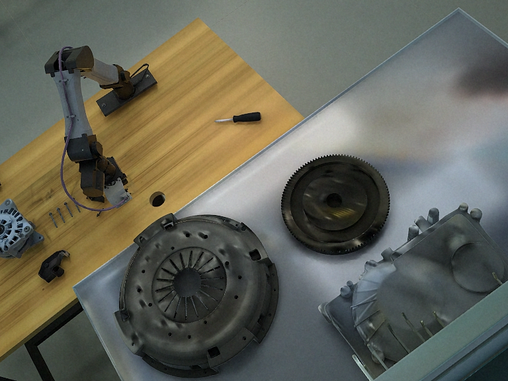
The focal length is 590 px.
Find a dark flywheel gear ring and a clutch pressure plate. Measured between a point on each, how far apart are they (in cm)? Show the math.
Dark flywheel gear ring: pixel (354, 212), depth ≈ 152.1 cm
Clutch pressure plate: pixel (188, 335), depth ≈ 145.4 cm
Offset across the image ≈ 51.5 cm
Depth offset = 152.1 − 145.4 = 6.7 cm
Total distance = √(offset across the image² + depth offset²) = √(51.5² + 6.7²) = 51.9 cm
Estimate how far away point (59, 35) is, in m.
3.302
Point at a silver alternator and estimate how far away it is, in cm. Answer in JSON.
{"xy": [8, 227], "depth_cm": 177.5}
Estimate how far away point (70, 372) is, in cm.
243.5
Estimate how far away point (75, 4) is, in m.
3.378
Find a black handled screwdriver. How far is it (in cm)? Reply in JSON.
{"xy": [255, 116], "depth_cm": 182.7}
